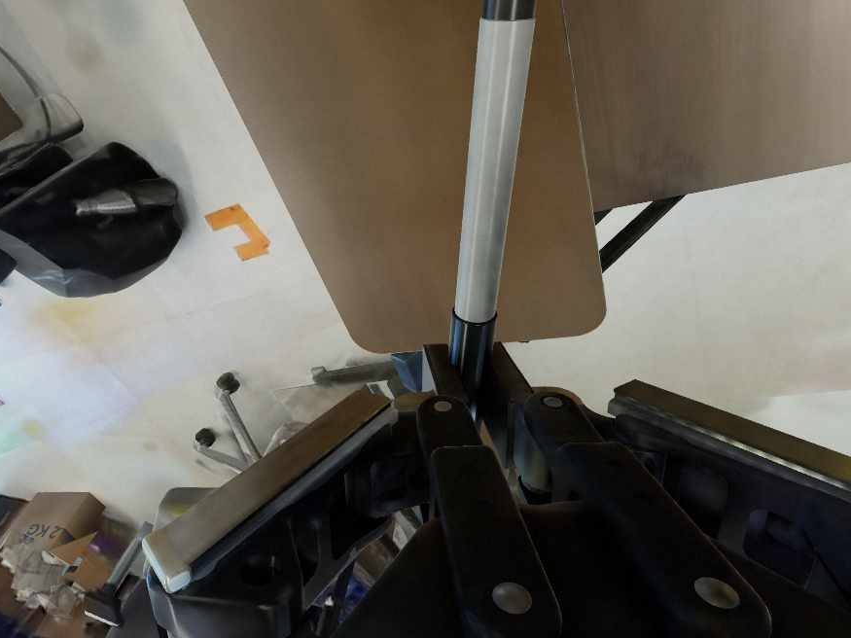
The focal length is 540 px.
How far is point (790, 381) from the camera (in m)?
1.23
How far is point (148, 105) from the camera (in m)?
1.23
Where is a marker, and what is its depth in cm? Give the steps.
Position in the image: (495, 74)
Edge pixels: (470, 121), (520, 127)
Apparent size = √((520 − 470)² + (127 − 121)²) = 50 px
Physical size ≈ 1.0 cm
Depth = focal length × physical size / apparent size = 540 × 1.0 / 50 = 10.8 cm
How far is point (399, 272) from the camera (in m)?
0.30
